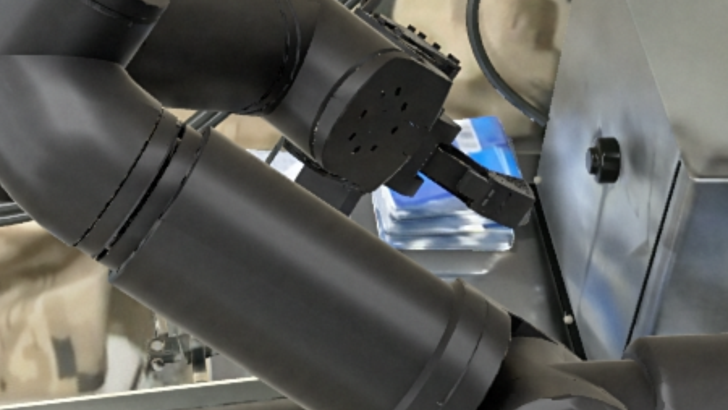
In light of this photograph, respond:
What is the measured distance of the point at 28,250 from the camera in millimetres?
1992

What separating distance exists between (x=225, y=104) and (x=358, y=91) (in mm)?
71

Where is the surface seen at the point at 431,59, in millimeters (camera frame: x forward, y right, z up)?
(1355, 39, 86)

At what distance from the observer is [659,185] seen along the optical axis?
1562 millimetres

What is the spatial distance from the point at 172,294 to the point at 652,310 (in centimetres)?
64.7

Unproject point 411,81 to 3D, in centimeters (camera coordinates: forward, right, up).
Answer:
(125.0, 2.6, 6.7)

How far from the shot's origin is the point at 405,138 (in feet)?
4.184

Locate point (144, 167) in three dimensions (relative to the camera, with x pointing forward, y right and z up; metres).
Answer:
(0.992, -0.096, 0.016)

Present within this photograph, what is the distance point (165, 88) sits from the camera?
1.153m

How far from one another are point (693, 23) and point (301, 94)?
1.560ft

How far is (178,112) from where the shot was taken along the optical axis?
1.916 meters

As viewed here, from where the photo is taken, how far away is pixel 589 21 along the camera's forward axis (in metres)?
1.724

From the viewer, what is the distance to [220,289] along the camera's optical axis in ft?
3.278

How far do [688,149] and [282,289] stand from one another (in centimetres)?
57.8

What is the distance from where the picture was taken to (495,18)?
1.897m

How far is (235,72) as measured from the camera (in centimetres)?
118.6
